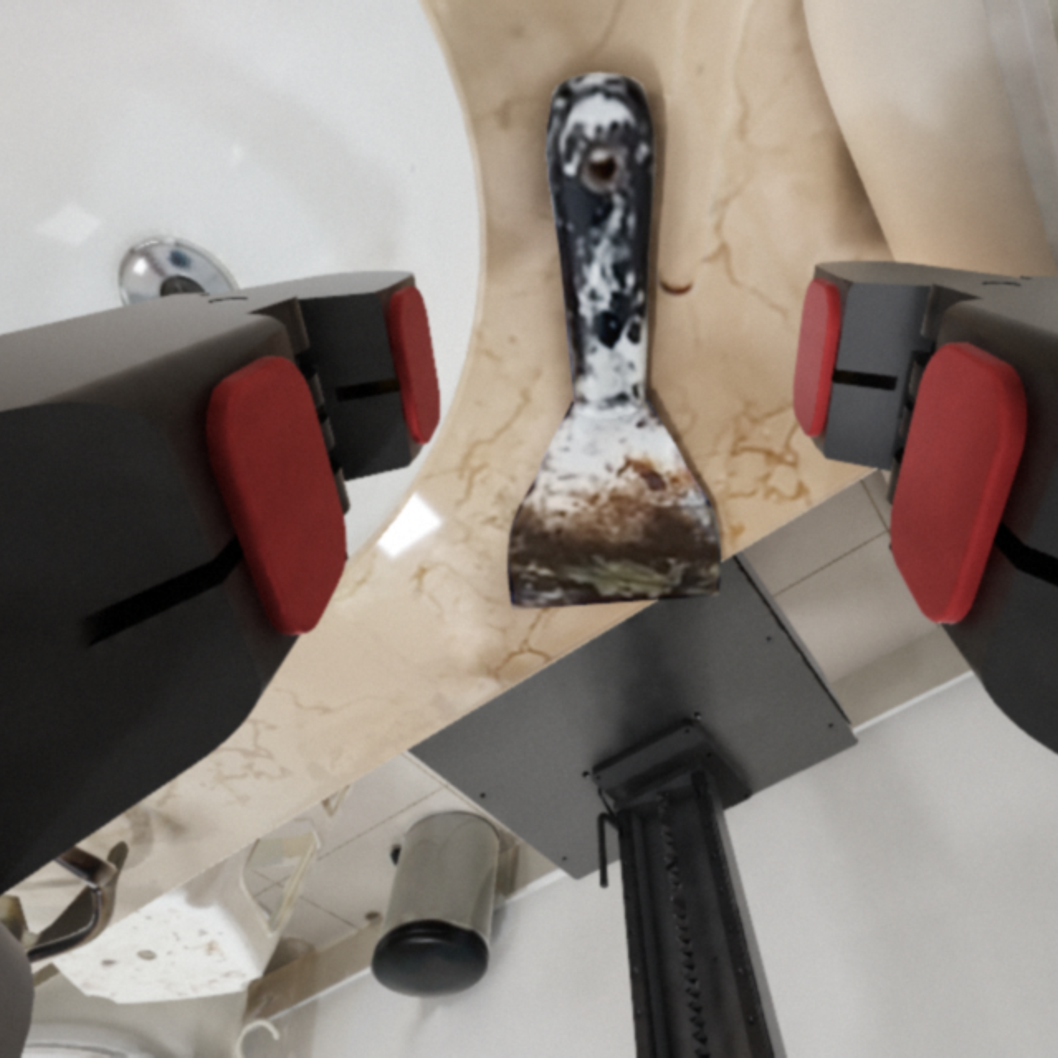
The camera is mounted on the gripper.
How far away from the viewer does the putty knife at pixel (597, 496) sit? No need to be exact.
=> 25 centimeters.
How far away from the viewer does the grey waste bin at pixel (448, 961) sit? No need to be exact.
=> 127 centimeters.
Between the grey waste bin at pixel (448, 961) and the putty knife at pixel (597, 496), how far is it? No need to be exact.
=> 142 centimeters.
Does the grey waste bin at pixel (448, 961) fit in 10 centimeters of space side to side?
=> No.
